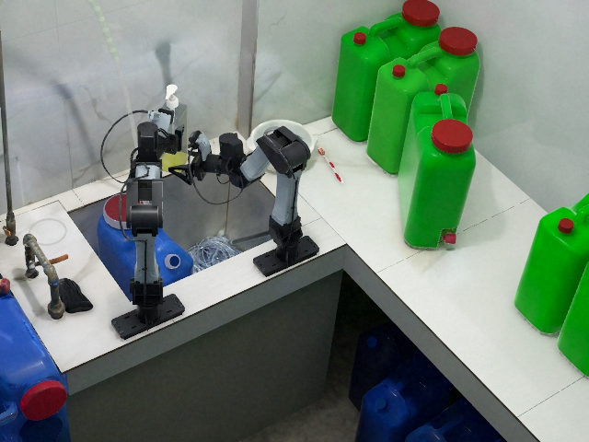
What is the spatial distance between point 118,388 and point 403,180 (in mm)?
1064

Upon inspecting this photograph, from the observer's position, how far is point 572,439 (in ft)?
8.861

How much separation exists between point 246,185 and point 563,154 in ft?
3.199

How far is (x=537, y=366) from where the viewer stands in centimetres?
286.6

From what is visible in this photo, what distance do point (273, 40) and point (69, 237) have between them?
862 millimetres

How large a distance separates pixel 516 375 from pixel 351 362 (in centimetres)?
117.8

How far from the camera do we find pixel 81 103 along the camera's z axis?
3027 millimetres

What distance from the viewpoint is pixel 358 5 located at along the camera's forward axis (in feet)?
10.827

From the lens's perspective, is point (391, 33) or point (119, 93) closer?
point (119, 93)

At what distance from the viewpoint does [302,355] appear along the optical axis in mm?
3528

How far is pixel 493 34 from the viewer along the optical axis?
10.591ft

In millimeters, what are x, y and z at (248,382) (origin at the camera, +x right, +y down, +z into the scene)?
(-154, 534, 3432)

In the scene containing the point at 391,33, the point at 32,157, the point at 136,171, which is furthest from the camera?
the point at 391,33

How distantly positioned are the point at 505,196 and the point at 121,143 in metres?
1.239

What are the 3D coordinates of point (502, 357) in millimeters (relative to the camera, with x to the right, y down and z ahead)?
(578, 379, 2878)

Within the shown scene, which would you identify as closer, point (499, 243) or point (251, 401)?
point (499, 243)

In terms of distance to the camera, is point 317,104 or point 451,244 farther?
point 317,104

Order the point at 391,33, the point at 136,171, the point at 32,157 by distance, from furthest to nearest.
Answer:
the point at 391,33, the point at 32,157, the point at 136,171

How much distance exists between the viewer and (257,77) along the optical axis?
10.718 feet

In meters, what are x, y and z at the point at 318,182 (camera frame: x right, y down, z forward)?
(0.078, -0.123, 3.333)

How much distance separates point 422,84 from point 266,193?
1.978 ft

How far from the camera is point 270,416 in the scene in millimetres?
3671

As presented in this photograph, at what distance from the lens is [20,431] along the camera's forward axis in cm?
278.7
